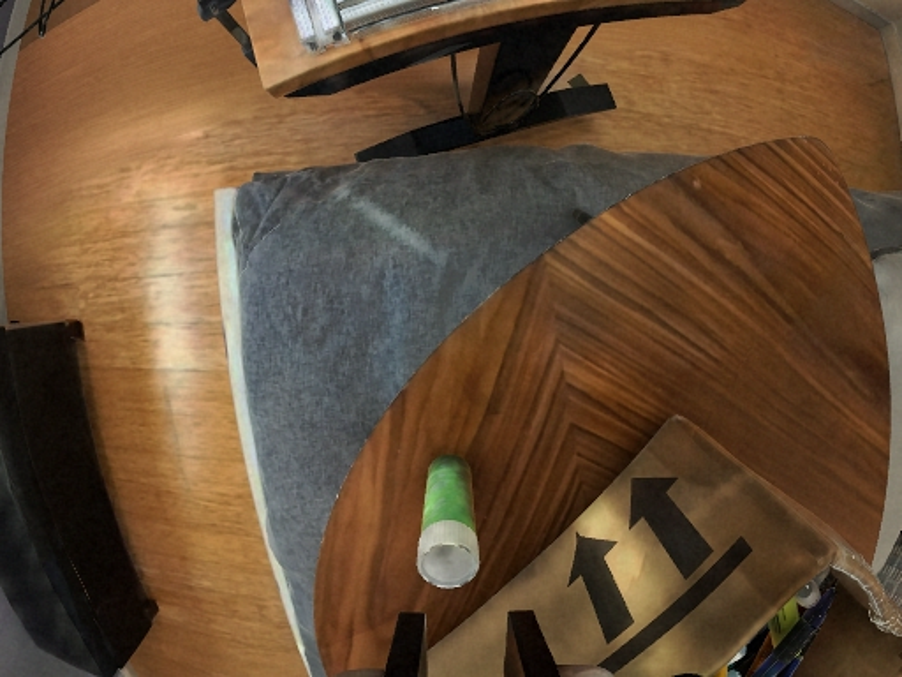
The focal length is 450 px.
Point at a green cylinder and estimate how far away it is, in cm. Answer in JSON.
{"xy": [444, 494], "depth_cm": 14.8}
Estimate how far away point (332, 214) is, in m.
0.645
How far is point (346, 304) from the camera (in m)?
0.641
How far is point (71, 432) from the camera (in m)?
1.032
